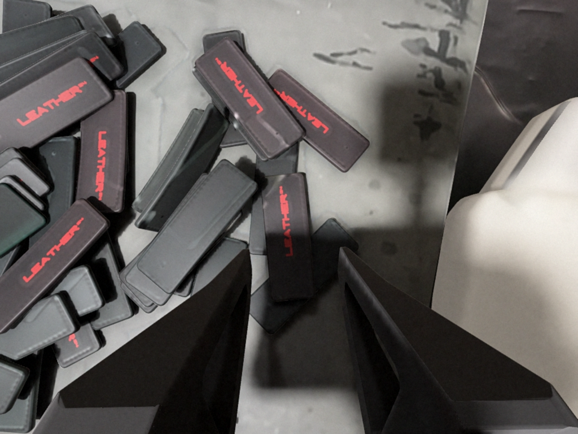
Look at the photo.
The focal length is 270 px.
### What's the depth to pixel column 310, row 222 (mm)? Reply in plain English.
Somewhere near 144 mm.

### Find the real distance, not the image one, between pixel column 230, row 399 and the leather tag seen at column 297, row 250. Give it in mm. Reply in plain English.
~69 mm

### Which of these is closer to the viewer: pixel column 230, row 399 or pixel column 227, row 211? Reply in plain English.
Closer: pixel column 230, row 399

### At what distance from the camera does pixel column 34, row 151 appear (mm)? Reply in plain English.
The camera is 141 mm from pixel column 34, row 151.

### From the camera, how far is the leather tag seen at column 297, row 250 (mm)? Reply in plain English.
Roughly 137 mm from the viewpoint.

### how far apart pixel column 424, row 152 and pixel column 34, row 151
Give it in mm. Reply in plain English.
They're about 207 mm apart.

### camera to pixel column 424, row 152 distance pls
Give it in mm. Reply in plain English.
Close to 147 mm.

